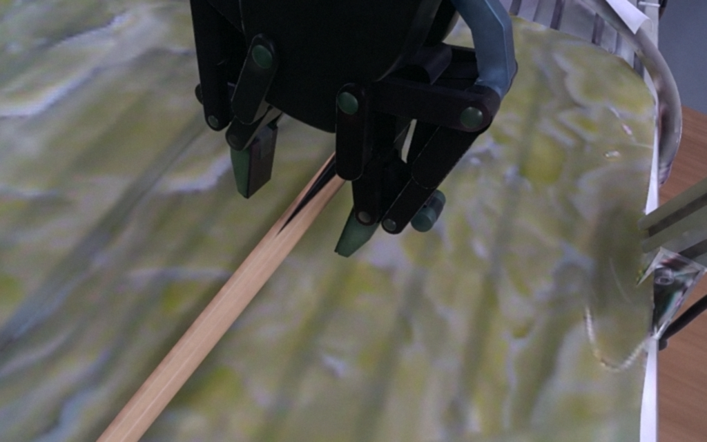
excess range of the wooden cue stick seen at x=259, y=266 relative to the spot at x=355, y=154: 6.5 centimetres.
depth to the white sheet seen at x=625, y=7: 34.3 centimetres.
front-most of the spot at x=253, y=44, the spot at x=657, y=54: The spot at x=253, y=44.
